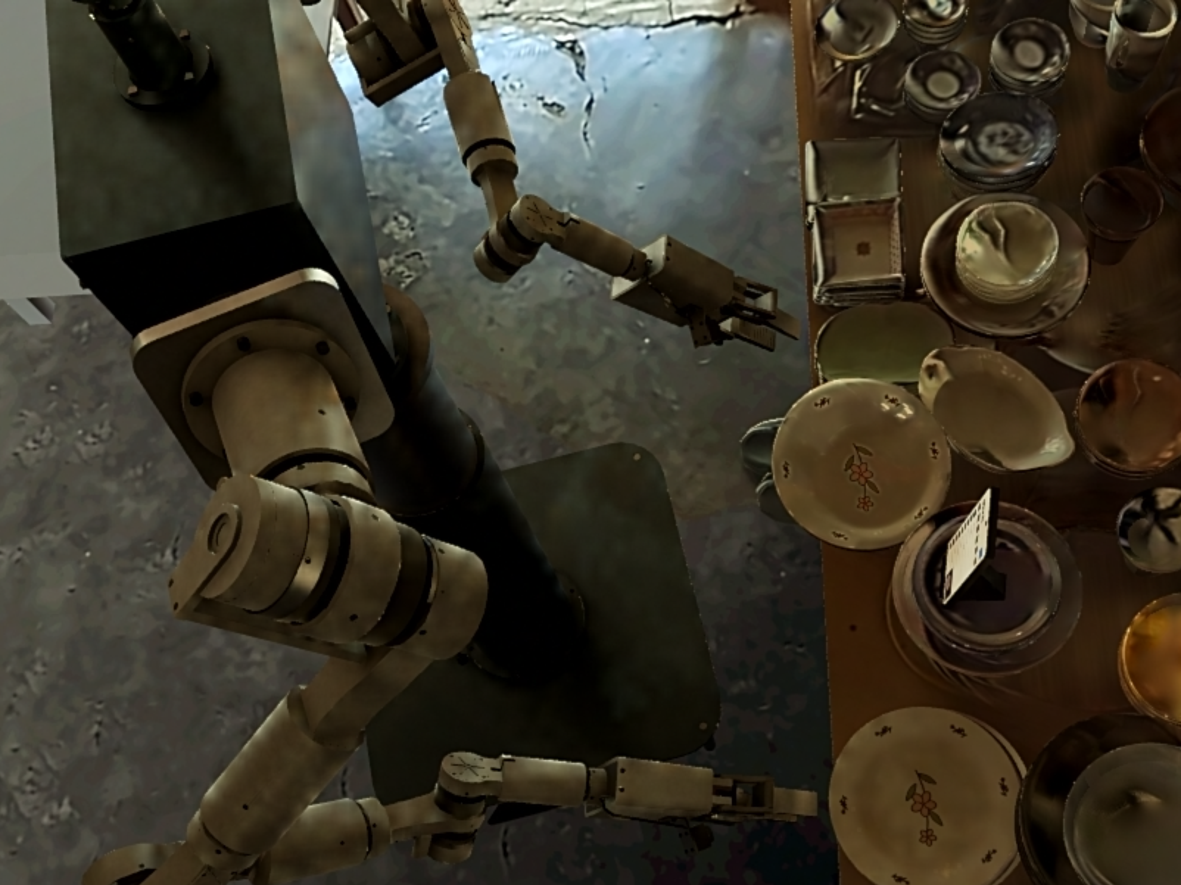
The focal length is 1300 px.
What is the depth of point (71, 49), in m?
0.921
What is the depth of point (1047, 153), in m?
1.521
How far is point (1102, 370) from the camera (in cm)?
143.6
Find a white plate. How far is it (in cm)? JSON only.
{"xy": [932, 790], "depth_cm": 133.1}
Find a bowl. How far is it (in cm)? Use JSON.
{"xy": [1022, 242], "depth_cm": 149.9}
